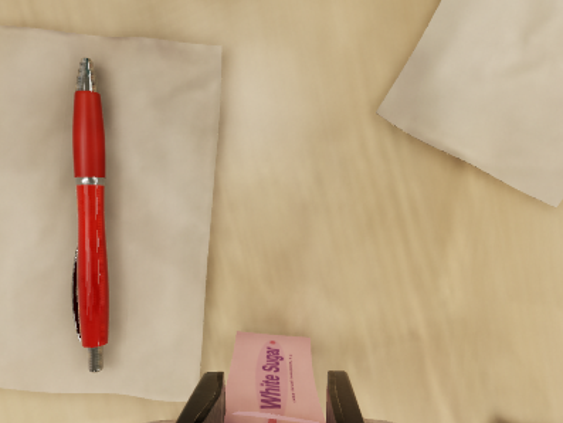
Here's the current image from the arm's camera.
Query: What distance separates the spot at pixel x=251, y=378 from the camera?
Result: It's 16.1 centimeters away.
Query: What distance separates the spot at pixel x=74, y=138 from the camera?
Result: It's 18.6 centimeters away.
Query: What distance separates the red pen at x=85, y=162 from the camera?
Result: It's 18.5 centimeters away.
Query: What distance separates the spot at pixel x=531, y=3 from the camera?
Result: It's 19.4 centimeters away.
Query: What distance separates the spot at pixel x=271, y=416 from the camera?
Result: It's 13.4 centimeters away.
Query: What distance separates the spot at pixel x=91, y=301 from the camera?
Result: It's 18.6 centimeters away.
